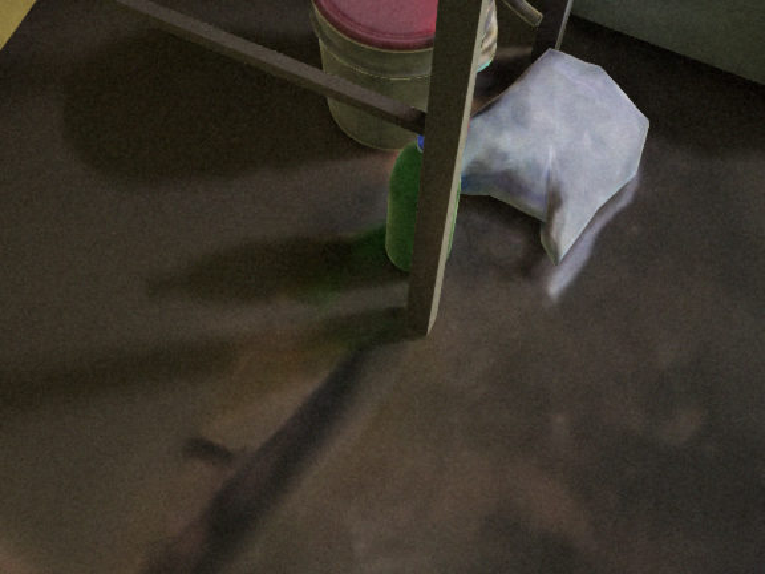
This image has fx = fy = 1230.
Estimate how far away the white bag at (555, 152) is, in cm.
194.2
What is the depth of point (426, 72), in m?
1.788
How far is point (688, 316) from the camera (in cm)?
186.9
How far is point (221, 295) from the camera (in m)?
1.939
